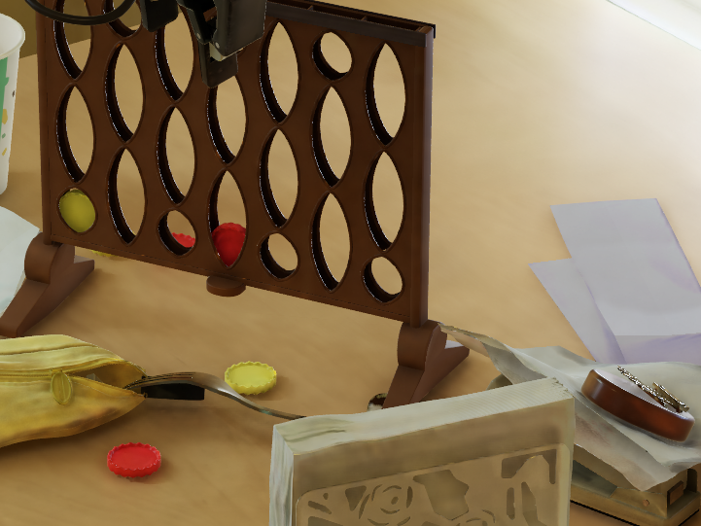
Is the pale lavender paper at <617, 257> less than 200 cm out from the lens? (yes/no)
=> no
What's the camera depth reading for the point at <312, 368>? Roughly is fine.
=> ~246 cm
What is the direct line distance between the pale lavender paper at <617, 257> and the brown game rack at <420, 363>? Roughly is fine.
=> ~24 cm
